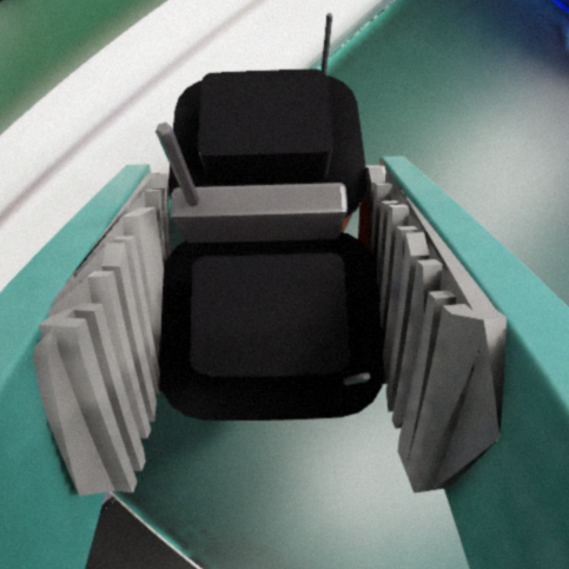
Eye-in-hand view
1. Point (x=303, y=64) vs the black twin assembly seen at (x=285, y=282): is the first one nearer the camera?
No
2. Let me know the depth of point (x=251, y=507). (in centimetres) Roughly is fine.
12 cm
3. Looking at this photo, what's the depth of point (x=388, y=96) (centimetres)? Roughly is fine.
14 cm
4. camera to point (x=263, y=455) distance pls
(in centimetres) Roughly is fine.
12 cm
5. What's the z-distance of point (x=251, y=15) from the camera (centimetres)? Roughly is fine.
13 cm
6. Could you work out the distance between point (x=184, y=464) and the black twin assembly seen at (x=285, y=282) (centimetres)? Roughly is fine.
8 cm
